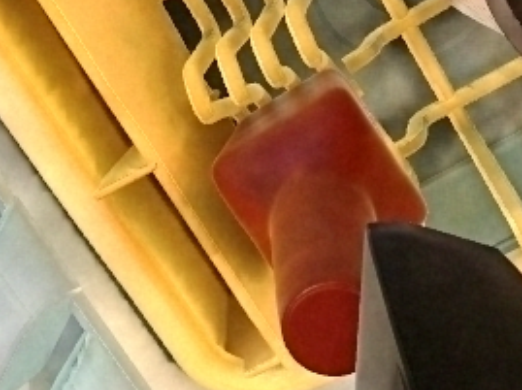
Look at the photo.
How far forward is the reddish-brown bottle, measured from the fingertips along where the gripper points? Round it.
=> About 8 cm
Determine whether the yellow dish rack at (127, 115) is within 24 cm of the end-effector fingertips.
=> Yes
